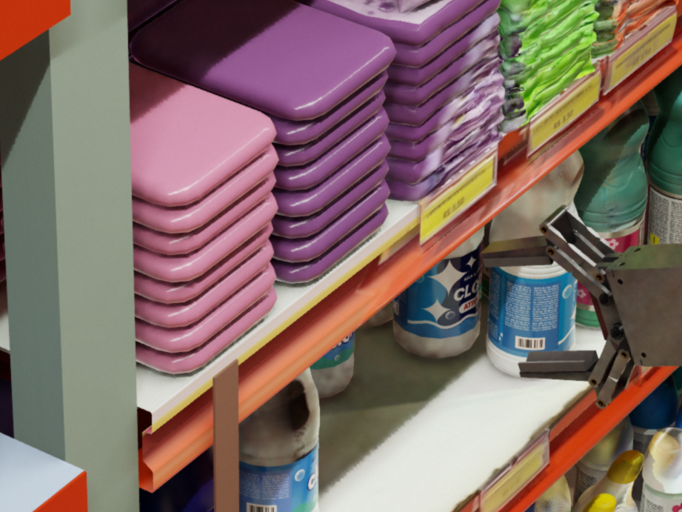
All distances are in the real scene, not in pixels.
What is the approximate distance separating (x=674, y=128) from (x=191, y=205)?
78.2cm

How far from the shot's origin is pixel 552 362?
2.721m

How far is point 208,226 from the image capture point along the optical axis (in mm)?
2480

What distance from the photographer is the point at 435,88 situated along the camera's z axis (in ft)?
8.800

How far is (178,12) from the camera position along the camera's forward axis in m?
2.638

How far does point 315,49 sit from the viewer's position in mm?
2595

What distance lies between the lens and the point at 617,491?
335.7cm

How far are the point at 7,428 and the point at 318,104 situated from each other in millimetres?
345

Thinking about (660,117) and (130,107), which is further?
(660,117)

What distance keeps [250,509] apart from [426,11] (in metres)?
0.448

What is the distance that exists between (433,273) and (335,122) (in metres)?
0.514

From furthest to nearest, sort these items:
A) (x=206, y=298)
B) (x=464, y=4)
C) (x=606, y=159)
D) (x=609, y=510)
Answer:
1. (x=609, y=510)
2. (x=606, y=159)
3. (x=464, y=4)
4. (x=206, y=298)

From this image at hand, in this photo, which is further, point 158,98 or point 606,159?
point 606,159

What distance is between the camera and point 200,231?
2.474 metres

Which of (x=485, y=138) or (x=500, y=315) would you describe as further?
(x=500, y=315)

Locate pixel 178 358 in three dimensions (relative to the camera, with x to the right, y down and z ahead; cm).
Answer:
(-11.4, 7.2, 252.1)

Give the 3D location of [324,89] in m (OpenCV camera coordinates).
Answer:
(-0.012, -0.118, 2.551)

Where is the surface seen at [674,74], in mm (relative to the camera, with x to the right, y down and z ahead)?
(289, -157, 3105)

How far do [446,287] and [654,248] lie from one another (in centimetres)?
46.0

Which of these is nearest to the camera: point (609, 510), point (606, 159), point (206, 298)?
point (206, 298)

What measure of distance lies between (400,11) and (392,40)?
0.023m

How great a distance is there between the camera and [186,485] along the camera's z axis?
2629 millimetres

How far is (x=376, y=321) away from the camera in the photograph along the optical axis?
315.7 cm
